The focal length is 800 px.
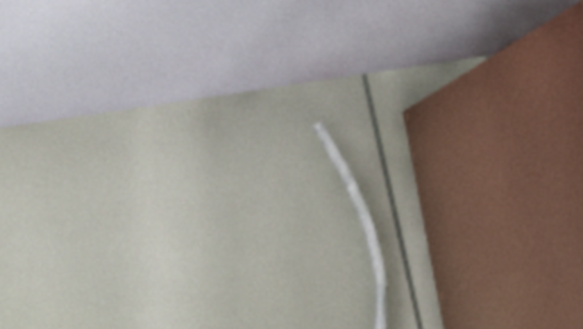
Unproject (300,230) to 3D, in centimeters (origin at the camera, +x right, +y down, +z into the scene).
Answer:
(0.3, 1.9, 23.6)

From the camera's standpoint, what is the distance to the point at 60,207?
0.217 metres

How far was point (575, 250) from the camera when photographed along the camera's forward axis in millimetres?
182

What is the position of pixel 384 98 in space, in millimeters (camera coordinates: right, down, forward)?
(30, -21, 253)

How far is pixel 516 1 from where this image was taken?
208mm

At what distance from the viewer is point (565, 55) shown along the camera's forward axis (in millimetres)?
179

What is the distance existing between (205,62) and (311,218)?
0.063 metres

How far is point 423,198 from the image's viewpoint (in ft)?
0.808

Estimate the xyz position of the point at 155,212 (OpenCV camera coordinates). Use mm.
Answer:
(-38, 13, 224)

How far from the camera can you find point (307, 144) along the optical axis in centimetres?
24.2

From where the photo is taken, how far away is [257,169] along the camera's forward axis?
0.773ft

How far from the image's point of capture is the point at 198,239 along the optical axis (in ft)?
0.743

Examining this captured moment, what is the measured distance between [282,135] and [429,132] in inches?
1.74

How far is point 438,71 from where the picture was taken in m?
0.261
